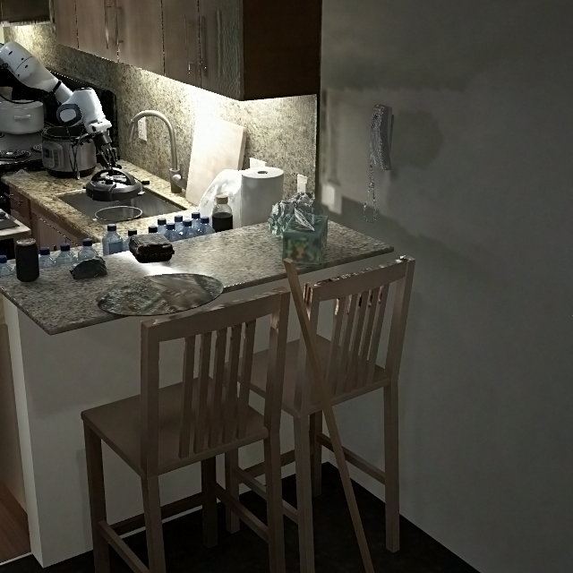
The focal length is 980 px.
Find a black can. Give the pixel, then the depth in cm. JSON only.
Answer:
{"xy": [23, 253], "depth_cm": 290.7}

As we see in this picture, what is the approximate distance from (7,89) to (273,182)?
2.40 metres

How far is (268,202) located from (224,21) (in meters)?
0.66

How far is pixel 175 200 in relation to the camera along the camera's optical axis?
4219 mm

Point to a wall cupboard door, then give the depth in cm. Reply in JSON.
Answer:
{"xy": [218, 19], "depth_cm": 326.6}

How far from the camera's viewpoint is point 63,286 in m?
2.93

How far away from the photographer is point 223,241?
332.3cm

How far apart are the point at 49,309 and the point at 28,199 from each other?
1752mm

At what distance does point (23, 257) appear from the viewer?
9.551ft

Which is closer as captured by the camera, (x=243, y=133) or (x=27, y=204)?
(x=243, y=133)

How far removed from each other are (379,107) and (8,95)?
286.2cm

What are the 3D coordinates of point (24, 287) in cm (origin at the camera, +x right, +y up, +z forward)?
(-77.7, -0.4, 291.8)

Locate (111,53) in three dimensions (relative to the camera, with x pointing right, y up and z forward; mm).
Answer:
(-716, 954, 4022)

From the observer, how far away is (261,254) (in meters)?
3.20

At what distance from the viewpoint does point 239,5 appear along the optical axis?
314.9 cm

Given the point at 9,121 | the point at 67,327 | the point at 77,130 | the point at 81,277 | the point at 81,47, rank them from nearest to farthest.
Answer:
1. the point at 67,327
2. the point at 81,277
3. the point at 81,47
4. the point at 77,130
5. the point at 9,121

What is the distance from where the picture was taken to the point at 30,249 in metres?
2.91

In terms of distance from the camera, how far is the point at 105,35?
4037 mm

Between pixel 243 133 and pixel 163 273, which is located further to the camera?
pixel 243 133
